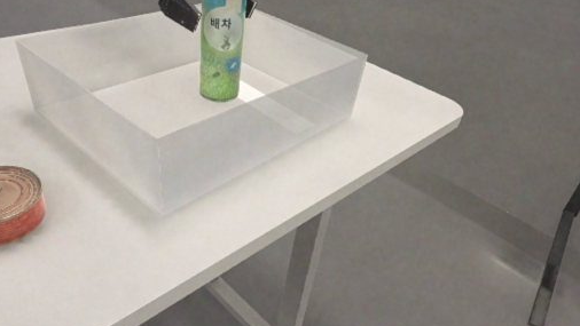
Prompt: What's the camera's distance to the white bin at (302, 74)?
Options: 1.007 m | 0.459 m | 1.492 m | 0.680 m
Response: 0.680 m

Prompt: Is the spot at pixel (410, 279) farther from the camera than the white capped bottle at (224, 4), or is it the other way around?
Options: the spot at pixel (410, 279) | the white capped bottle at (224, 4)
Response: the spot at pixel (410, 279)

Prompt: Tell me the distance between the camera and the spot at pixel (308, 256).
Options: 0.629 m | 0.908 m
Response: 0.908 m

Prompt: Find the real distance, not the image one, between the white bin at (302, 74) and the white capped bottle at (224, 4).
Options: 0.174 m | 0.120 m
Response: 0.174 m

